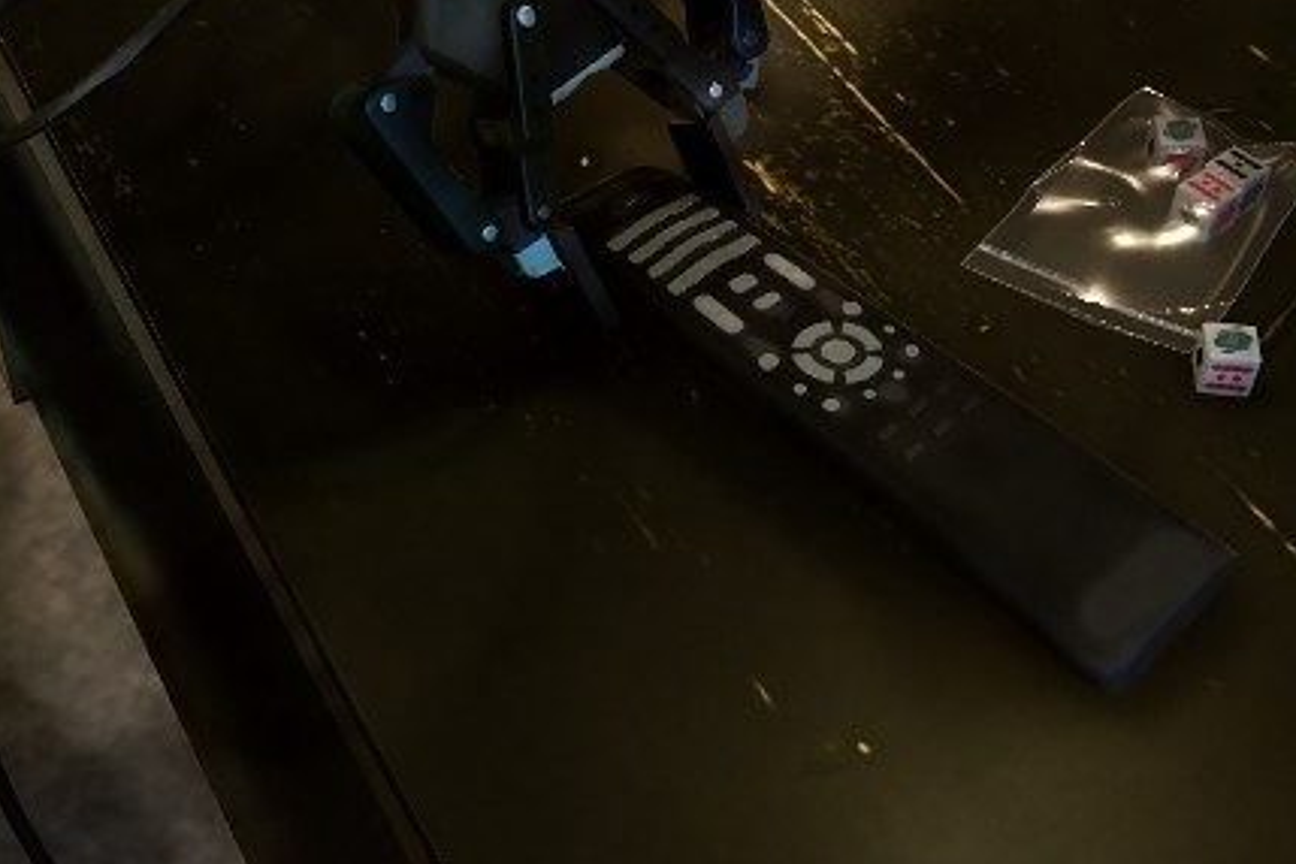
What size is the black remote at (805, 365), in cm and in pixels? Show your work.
Physical span ≈ 22.9 cm
Opposite edges: (568, 198), (1181, 631)
Span in the image = √((1181 - 568)² + (631 - 198)²) = 751 px
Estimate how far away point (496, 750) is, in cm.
54.3
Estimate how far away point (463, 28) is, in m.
0.583
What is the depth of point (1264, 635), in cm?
56.8
